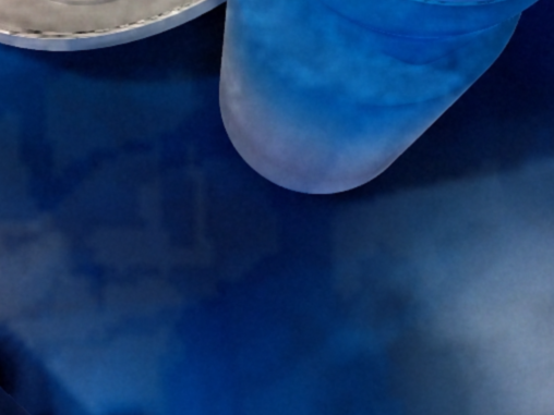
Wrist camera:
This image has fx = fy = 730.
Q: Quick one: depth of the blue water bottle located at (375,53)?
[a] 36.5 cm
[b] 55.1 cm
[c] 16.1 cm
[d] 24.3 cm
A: [c] 16.1 cm
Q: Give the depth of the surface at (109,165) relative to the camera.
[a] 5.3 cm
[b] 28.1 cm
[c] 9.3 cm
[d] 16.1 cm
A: [b] 28.1 cm
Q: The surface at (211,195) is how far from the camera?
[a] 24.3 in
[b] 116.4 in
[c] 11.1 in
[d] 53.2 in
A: [c] 11.1 in
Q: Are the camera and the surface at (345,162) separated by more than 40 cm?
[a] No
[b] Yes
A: [a] No
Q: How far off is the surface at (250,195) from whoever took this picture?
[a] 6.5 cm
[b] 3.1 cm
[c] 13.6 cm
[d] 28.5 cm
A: [d] 28.5 cm
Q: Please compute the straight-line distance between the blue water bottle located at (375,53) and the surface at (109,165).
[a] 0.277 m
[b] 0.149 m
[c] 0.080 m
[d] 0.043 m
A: [b] 0.149 m
